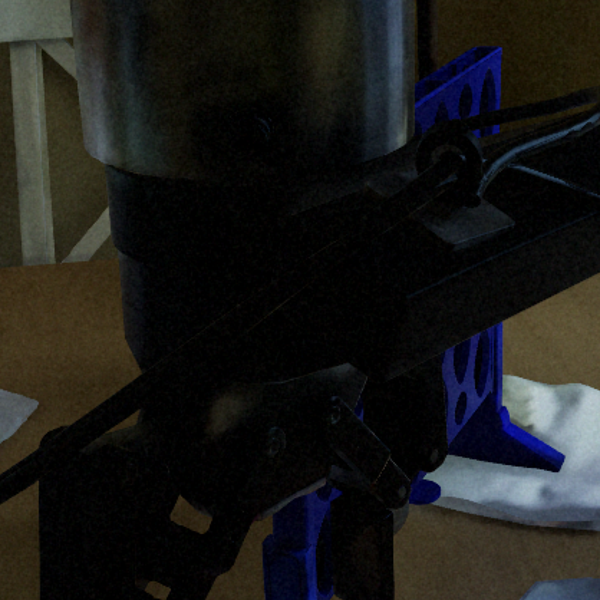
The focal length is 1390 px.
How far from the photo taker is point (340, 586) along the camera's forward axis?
46.9 centimetres

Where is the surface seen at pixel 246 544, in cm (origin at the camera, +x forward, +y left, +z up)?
(75.0, 2.9, -13.3)

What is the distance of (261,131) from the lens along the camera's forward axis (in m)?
0.322

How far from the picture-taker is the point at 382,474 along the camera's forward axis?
1.430 ft

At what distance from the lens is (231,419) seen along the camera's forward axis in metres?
0.380

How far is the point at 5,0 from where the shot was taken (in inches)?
66.00

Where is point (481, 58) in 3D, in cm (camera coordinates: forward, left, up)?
(73.6, -9.5, 12.6)

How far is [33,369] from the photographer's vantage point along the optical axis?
0.982 metres

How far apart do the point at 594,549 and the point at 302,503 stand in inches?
9.20

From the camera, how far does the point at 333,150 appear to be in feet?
1.114

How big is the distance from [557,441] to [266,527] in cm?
18.9

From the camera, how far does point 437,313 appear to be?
288mm

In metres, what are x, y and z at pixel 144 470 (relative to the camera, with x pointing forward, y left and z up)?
(0.354, 0.040, -0.044)

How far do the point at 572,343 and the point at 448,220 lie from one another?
0.708 metres

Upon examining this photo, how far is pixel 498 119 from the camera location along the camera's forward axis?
0.427 meters
